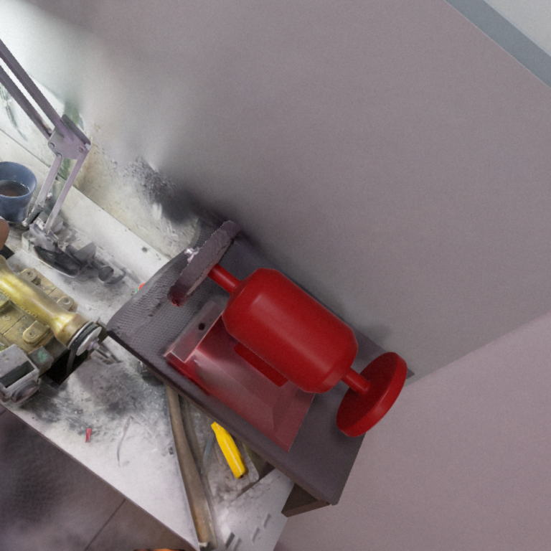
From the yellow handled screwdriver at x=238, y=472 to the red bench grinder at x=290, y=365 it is thirty-one centimetres.
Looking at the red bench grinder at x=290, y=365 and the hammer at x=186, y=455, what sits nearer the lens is the red bench grinder.
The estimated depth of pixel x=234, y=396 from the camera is sixty-eight centimetres.
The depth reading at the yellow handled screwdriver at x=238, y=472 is eighty-two centimetres.
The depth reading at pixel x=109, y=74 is sixty-seven centimetres.
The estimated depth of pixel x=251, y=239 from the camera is seventy-five centimetres.
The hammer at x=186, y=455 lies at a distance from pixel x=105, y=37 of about sixty-four centimetres.
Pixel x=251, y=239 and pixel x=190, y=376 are twenty-three centimetres apart.
